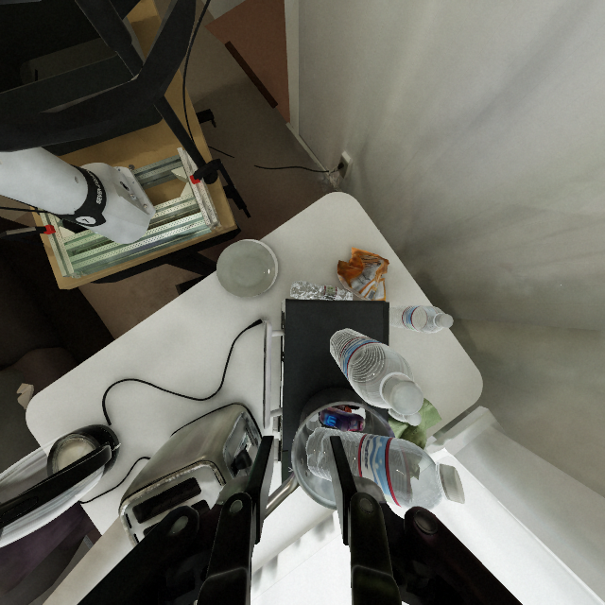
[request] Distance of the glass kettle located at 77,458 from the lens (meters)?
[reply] approx. 0.426 m
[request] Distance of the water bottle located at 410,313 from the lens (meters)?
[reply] approx. 0.415 m
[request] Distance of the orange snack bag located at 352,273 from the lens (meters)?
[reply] approx. 0.487 m
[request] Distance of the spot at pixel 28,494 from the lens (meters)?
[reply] approx. 0.332 m
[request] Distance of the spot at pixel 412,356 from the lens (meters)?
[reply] approx. 0.541 m
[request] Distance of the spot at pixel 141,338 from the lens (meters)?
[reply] approx. 0.527 m
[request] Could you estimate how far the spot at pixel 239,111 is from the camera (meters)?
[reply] approx. 1.313 m
